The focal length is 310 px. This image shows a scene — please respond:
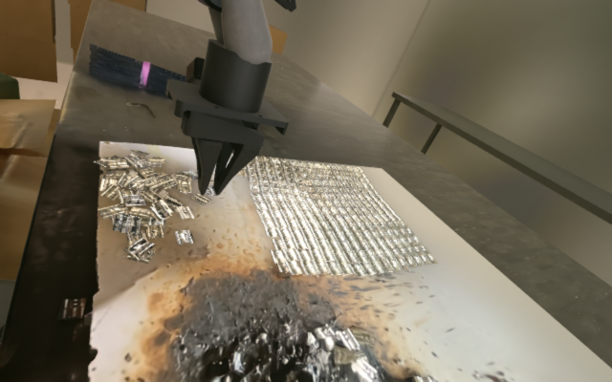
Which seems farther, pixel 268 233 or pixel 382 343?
pixel 268 233

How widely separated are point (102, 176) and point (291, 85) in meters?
0.940

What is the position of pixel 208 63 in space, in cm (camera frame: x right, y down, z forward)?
(-8.0, -10.6, 25.4)

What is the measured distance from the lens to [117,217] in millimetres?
275

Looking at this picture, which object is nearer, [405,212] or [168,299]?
[168,299]

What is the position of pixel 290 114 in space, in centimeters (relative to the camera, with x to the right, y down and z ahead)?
(-4.4, -21.2, 84.6)

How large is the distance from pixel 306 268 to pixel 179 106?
19.0 centimetres

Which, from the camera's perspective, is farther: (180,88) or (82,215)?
(82,215)

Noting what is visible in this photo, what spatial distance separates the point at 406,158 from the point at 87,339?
0.830 m

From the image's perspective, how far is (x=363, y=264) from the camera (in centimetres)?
35.4

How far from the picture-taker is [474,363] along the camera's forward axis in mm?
287

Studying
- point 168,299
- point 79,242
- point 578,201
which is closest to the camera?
point 168,299

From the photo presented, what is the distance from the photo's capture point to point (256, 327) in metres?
0.239

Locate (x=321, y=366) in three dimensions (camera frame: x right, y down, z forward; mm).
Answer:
(12, 131, 229)

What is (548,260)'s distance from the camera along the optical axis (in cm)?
62.4

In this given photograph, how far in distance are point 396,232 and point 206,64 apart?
327 mm

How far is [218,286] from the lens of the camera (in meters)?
0.259

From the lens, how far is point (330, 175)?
0.526 m

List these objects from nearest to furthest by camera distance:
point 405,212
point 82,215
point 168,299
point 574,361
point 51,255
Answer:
point 168,299, point 51,255, point 82,215, point 574,361, point 405,212

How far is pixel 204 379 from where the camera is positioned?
0.195 meters

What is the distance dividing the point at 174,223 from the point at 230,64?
0.161m

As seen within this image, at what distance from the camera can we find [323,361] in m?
0.231

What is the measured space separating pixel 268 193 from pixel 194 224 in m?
0.120
